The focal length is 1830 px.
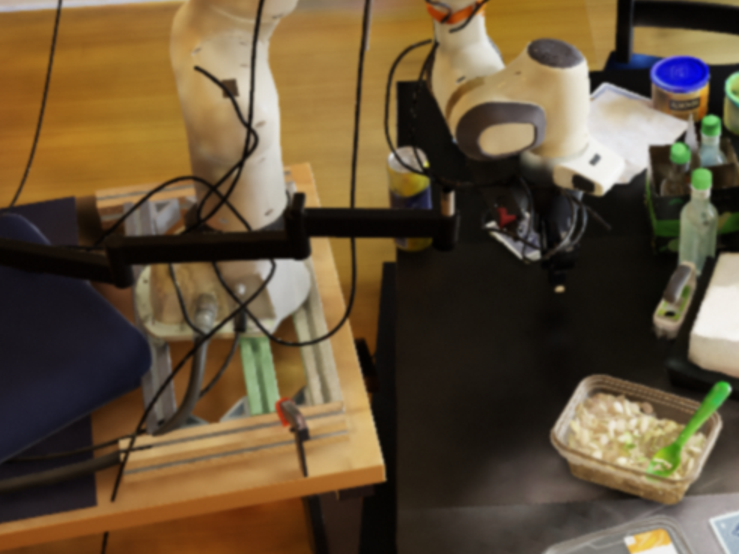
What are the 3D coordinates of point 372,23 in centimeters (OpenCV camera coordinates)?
(0.7, -59.2, 427.3)

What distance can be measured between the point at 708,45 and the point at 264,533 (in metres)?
1.662

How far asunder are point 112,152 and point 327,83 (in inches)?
20.02

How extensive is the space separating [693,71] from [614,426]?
2.351 feet

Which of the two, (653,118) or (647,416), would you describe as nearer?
(647,416)

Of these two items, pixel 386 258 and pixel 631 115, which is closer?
pixel 631 115

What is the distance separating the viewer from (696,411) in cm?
216.8

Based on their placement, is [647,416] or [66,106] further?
[66,106]

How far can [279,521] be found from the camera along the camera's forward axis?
3.157 meters

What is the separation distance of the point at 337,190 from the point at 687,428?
1.762 m

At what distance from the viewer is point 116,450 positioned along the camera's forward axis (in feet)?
7.181

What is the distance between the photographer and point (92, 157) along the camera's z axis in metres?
3.968

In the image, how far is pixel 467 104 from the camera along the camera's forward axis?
219.4cm

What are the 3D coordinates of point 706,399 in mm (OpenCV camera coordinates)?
(404, 147, 2172)

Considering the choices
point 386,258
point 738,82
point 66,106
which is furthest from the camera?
point 66,106

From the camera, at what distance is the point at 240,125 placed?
203.6 cm

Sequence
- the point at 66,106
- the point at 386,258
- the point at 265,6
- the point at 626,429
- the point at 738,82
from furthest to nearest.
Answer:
the point at 66,106
the point at 386,258
the point at 738,82
the point at 626,429
the point at 265,6

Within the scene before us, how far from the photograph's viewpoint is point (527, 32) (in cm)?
420.0

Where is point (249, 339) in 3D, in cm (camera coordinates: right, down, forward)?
(-15.1, 7.9, 230.3)

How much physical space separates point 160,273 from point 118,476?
0.928 ft

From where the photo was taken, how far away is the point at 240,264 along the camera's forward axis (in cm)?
225.6

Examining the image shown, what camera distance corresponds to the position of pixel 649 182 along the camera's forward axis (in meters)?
2.489

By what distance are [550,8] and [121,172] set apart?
109.1 centimetres
